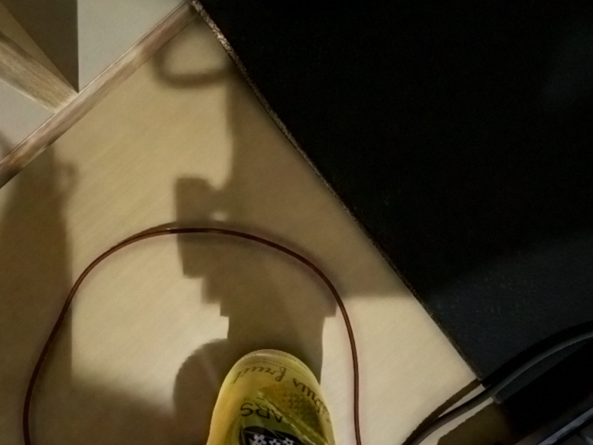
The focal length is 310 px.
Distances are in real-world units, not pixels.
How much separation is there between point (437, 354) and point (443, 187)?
11.4cm

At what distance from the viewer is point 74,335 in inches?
7.39

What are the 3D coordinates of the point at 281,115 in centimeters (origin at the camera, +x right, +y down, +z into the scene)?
(-1.3, -7.0, 21.1)

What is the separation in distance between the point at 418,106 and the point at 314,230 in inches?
4.19

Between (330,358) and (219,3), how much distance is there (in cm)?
23.9

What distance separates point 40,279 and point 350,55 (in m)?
0.257

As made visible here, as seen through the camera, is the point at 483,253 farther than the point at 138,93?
Yes

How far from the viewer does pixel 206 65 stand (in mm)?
209

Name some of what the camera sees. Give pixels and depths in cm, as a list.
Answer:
- keyboard cable (510,374): 21.6 cm
- mouse cable (348,325): 21.0 cm

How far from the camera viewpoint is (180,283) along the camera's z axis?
199mm

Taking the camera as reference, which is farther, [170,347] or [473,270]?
[473,270]

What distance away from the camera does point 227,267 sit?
0.670 feet

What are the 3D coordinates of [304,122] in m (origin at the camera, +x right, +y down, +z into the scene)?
(0.003, -0.065, 0.213)

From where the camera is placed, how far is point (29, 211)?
18.8 centimetres

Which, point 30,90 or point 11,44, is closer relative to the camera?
point 11,44

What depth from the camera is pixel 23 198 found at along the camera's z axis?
18.8 centimetres

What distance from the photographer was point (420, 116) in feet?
0.734

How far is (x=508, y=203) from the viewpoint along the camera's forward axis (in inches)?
9.00
